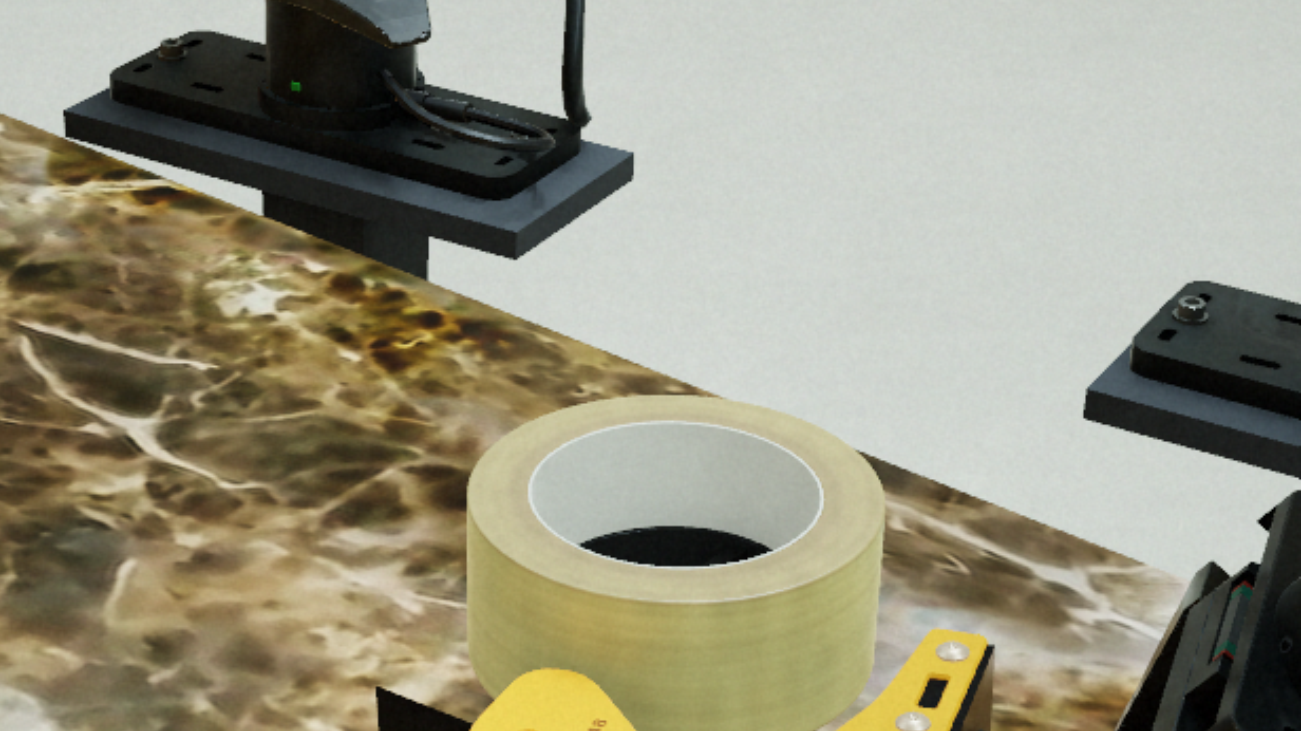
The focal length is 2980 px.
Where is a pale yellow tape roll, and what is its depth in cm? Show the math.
Position in the image: (820, 512)
Edges: (467, 577), (880, 577)
Apparent span = 880 - 467 = 413 px
Physical span ≈ 10.7 cm
Depth = focal length × physical span / apparent span = 2980 × 10.7 / 413 = 77.2 cm
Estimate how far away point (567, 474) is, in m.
0.81
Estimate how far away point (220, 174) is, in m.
1.23
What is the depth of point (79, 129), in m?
1.26
